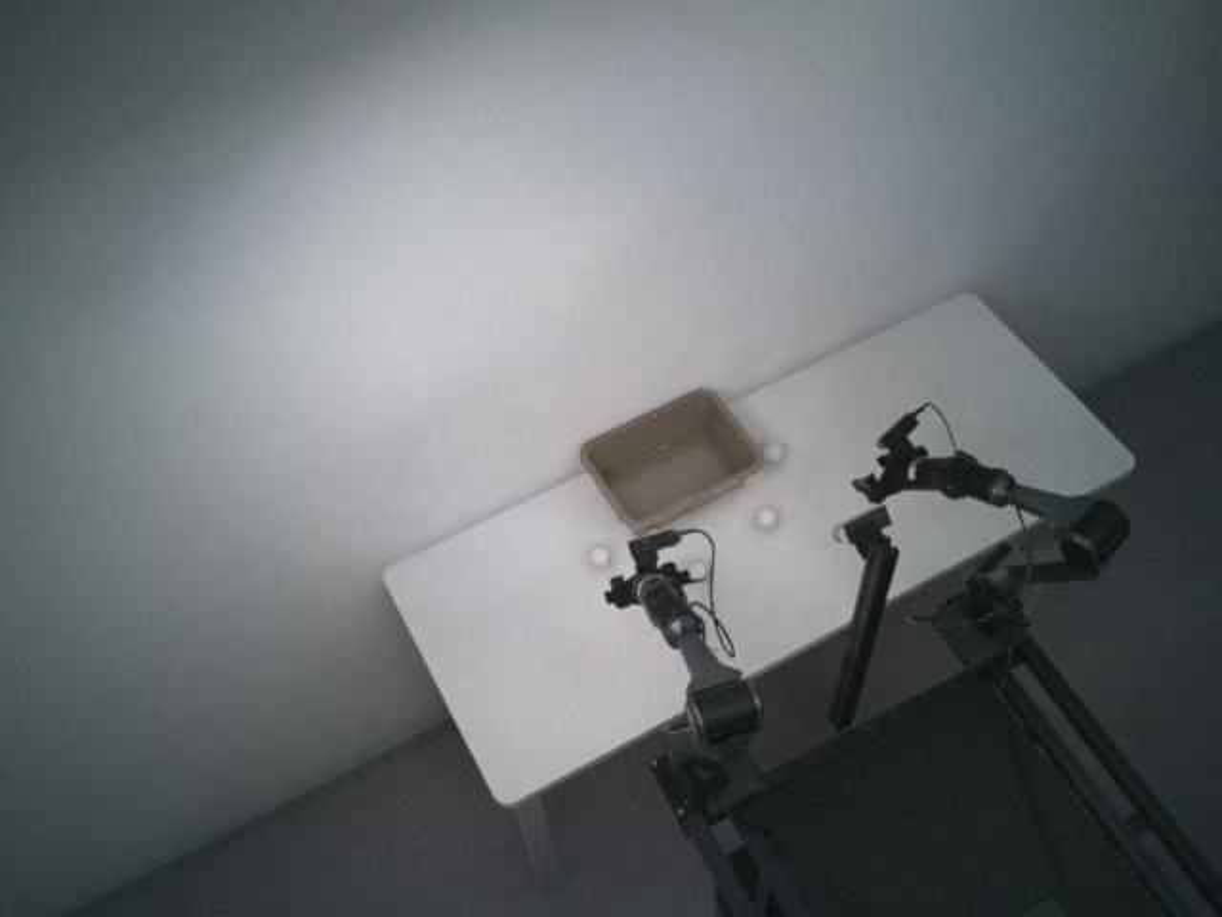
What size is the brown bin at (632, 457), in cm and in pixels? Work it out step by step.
Actual span ≈ 30.5 cm
Edge pixels: (603, 494), (740, 426)
Span in pixels = sqrt((740 - 603)^2 + (494 - 426)^2) = 153 px
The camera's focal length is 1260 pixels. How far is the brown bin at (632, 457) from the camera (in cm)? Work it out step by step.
Distance = focal length * actual span / span in pixels = 1260 * 30.5 / 153 = 251.2 cm
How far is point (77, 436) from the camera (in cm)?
178.7
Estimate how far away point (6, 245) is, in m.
1.51
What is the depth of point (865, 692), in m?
3.02
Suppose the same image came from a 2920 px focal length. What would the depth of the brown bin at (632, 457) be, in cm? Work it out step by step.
Distance = focal length * actual span / span in pixels = 2920 * 30.5 / 153 = 582.1 cm
